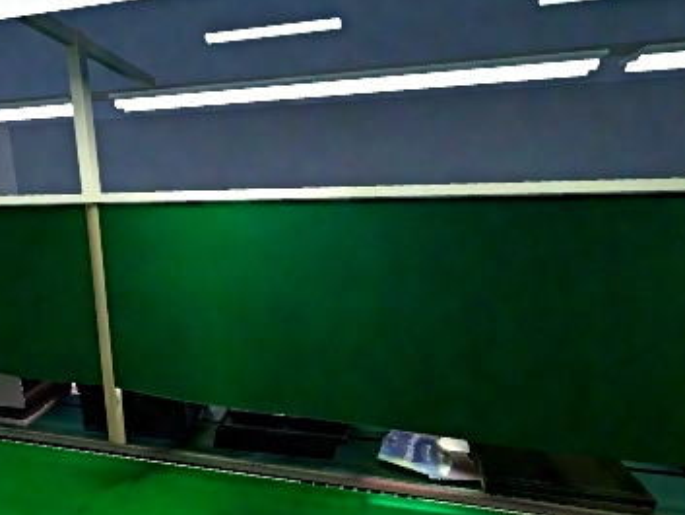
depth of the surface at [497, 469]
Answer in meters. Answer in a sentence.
The distance from the camera to the surface at [497, 469] is 1.33 m.

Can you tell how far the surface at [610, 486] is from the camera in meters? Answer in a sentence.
The camera sees the surface at [610, 486] at a depth of 1.31 m.

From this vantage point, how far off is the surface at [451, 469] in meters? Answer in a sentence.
The range from the camera to the surface at [451, 469] is 1.35 m.

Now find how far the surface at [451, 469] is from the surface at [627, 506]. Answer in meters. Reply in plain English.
Straight-line distance, the surface at [627, 506] to the surface at [451, 469]: 0.43 m.

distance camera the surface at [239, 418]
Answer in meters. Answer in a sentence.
By my estimate, the surface at [239, 418] is 1.37 m from the camera.

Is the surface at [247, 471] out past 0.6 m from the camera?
Yes.

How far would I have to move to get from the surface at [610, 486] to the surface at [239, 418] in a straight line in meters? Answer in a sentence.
The distance separating the surface at [610, 486] and the surface at [239, 418] is roughly 1.08 m.

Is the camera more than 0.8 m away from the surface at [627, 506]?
Yes.

